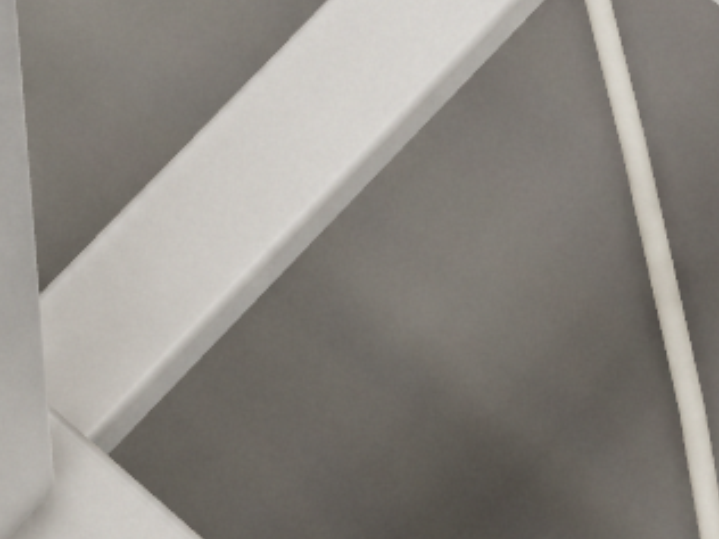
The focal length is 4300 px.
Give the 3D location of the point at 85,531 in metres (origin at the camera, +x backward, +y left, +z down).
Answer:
(-1.031, 0.066, 0.063)

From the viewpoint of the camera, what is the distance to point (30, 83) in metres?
1.209

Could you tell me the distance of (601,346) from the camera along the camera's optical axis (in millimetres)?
1190

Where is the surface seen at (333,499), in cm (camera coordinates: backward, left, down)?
(-117.2, 0.7, 6.3)

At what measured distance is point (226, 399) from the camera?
118.0 cm

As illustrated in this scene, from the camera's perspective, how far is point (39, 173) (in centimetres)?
120.0

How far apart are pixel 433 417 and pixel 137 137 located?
11.6cm

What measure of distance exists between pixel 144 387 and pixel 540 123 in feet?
0.672

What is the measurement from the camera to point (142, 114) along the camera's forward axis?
1.207 metres

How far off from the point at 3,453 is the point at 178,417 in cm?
21.2

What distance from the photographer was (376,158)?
1.079 m

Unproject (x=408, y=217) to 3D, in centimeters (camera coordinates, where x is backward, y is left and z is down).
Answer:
(-120.0, -1.4, -1.5)

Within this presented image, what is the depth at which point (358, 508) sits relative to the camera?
1172mm

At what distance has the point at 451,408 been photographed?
1182 mm

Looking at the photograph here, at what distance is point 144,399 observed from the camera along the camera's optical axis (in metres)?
1.055
